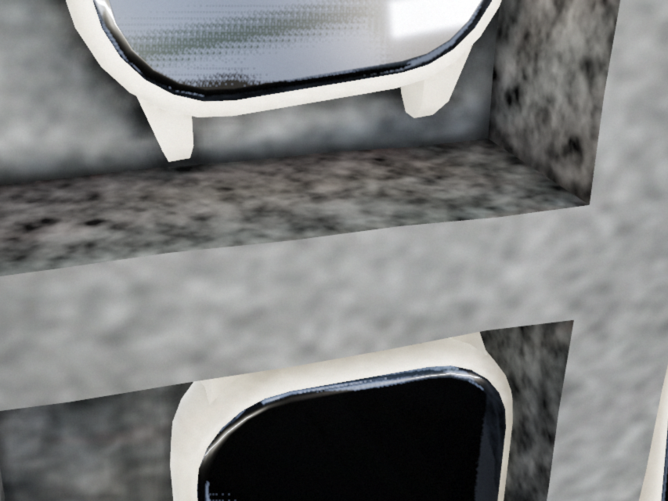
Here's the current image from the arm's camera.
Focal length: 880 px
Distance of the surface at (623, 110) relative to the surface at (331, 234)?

2.8 centimetres

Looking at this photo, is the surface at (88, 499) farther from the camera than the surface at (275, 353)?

yep

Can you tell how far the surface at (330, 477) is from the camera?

9.3 centimetres

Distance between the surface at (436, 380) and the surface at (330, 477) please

1.5 centimetres

